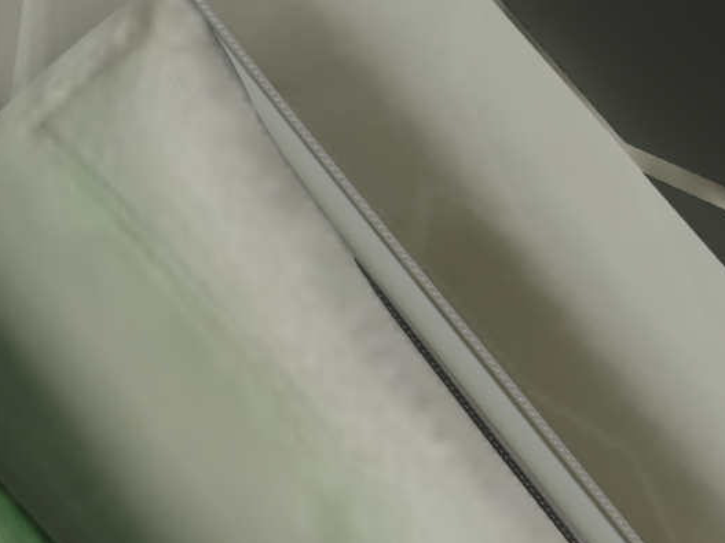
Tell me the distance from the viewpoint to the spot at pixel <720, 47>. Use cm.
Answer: Approx. 32.0 cm.
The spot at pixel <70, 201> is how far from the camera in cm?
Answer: Approx. 30.7 cm.
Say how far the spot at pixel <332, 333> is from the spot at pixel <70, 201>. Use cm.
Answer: Approx. 3.9 cm.
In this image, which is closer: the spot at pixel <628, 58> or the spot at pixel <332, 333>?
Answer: The spot at pixel <332, 333>.
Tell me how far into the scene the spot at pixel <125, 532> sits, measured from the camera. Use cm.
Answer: Approx. 31.6 cm.
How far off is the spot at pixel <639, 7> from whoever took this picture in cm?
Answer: Approx. 33.2 cm.
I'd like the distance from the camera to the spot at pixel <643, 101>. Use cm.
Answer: Approx. 34.8 cm.
